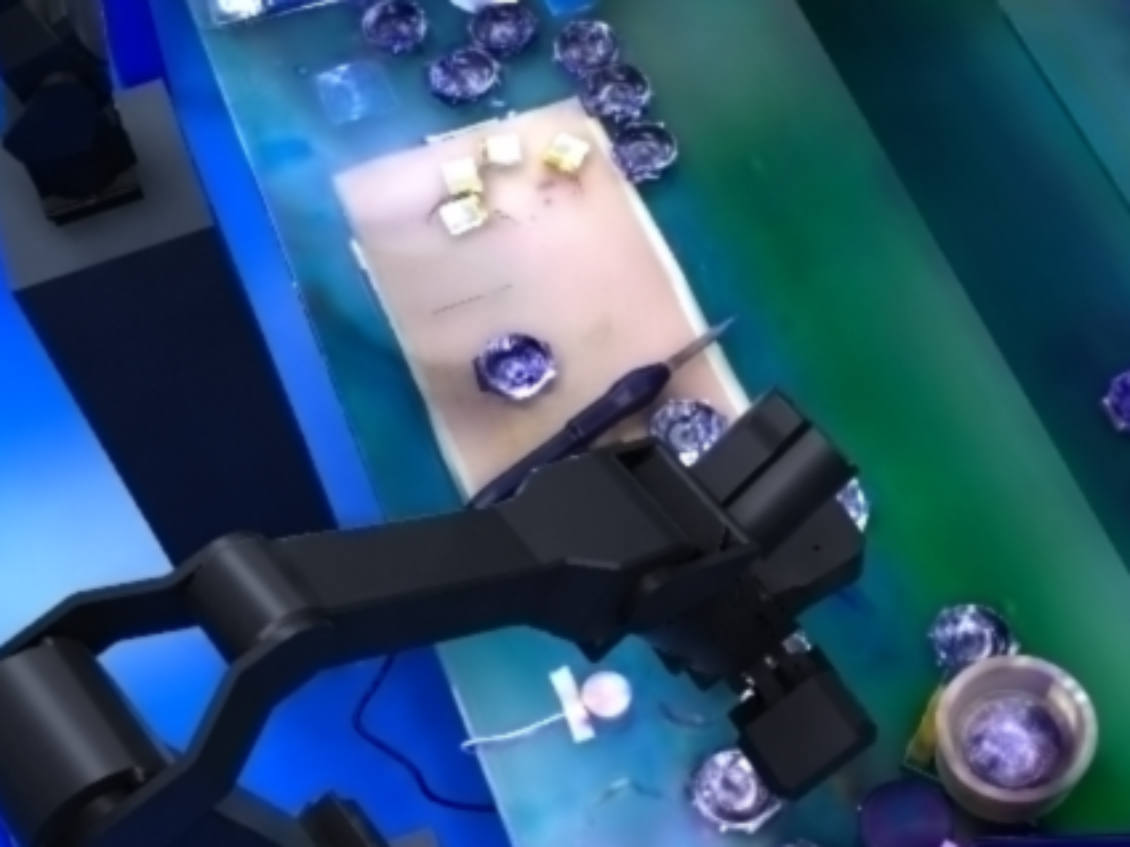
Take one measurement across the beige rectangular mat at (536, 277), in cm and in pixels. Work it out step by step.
Real size ≈ 19.1 cm
Edges: (392, 344), (655, 223)
Apparent size = √((655 − 392)² + (344 − 223)²) = 289 px
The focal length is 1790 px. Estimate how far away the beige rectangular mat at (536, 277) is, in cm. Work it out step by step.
Depth = focal length × real size ÷ apparent size = 1790 × 19.1 ÷ 289 = 118.3 cm
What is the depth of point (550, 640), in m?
1.054
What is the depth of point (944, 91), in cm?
122.3
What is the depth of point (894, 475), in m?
1.092
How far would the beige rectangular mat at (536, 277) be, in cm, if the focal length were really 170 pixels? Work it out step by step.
Depth = focal length × real size ÷ apparent size = 170 × 19.1 ÷ 289 = 11.2 cm
